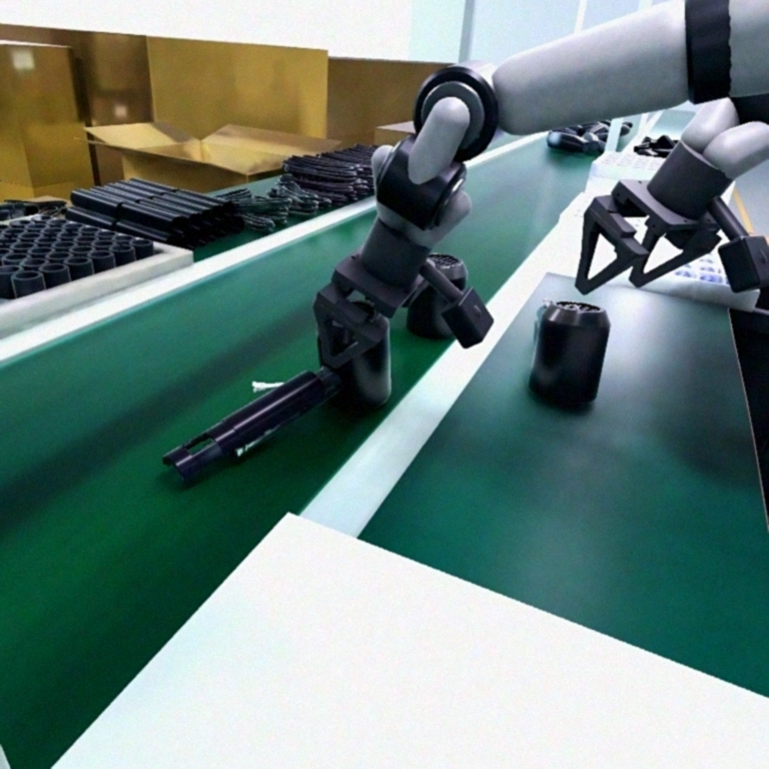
Please work out how wide the black handle cover at column 292, row 390 is. Measure in cm.
=> 3.0
What is the longest measurement of the black handle cover at column 292, row 390? Measure in cm.
=> 15.9
